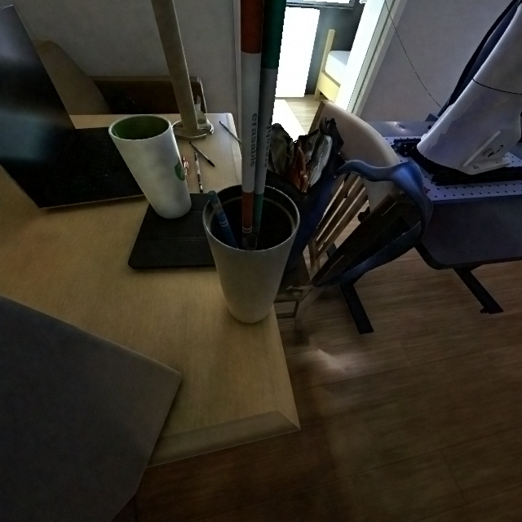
the blue pencil at x=214, y=203 / the long tube at x=167, y=29 distance: 56.6 cm.
the white mug at x=152, y=158 - width: 8.4 cm.
